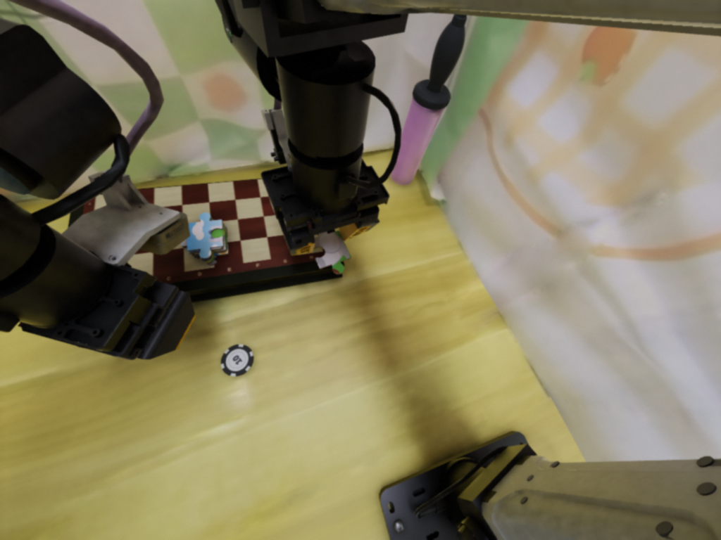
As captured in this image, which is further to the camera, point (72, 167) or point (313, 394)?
point (313, 394)

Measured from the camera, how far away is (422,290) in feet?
1.41

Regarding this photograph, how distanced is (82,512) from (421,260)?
50.1cm

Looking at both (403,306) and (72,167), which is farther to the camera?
(403,306)

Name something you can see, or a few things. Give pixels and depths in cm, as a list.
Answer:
- round chip (240, 361): 34.8 cm

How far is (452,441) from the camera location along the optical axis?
34.4 cm

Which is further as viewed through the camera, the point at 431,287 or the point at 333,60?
the point at 431,287

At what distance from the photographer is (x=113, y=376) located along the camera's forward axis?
1.070 ft

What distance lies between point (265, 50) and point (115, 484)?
428 millimetres

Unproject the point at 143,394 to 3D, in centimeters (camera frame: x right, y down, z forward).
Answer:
(-26.2, 15.0, 32.3)

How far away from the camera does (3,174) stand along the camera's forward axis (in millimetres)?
138

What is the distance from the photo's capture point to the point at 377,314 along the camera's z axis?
40.2 cm

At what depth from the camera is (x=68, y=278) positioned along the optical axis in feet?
0.55

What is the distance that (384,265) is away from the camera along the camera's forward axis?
0.44m

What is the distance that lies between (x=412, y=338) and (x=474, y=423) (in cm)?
13.4

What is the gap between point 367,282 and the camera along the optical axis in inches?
16.60

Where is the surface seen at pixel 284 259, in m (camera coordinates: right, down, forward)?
(-0.106, -0.015, 0.370)

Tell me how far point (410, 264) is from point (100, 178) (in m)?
0.37
